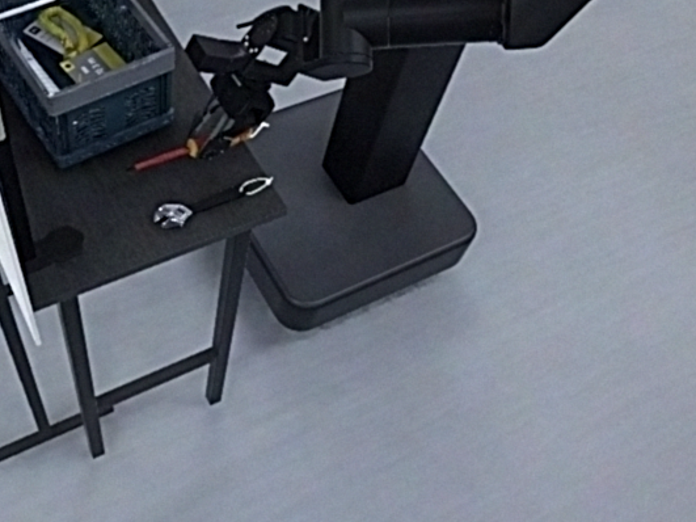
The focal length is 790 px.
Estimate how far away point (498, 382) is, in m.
2.022
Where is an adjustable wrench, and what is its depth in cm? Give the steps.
Pixel: (176, 220)
Edge pixels: (154, 221), (244, 196)
Apparent size = √((244 − 154)² + (221 − 196)²) = 93 px
Real size ≈ 14.1 cm
Distance from the camera = focal length × real size / apparent size = 790 × 14.1 / 93 = 119.8 cm
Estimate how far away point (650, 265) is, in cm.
226.1
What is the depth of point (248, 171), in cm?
121.6
